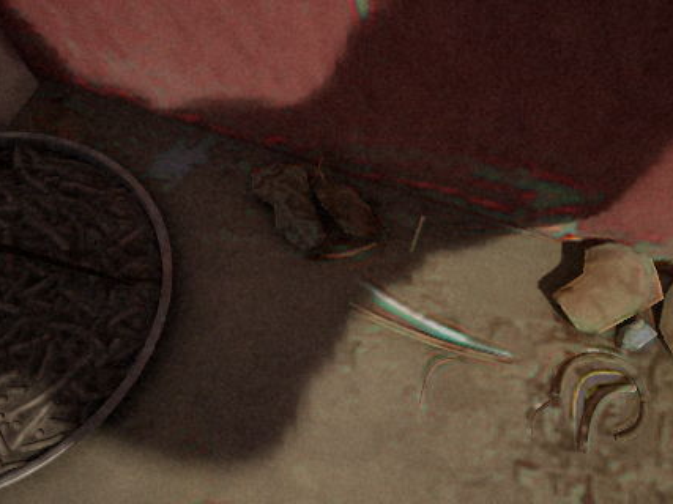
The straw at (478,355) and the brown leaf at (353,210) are 4 inches apart.
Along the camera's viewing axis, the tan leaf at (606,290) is 8 inches out.
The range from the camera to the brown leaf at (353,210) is 8 inches.
